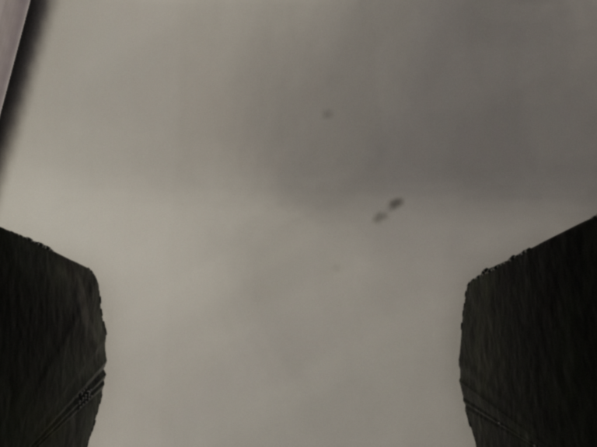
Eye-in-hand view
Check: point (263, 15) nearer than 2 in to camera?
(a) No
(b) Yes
a
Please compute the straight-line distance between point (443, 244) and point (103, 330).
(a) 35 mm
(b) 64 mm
b
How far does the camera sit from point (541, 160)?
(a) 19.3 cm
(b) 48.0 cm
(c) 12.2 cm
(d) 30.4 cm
c
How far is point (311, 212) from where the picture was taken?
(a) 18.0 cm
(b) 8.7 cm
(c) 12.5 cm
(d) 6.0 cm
c
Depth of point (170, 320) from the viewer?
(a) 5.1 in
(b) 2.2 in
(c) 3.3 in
a
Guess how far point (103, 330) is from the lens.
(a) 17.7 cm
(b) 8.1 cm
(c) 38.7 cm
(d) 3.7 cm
b
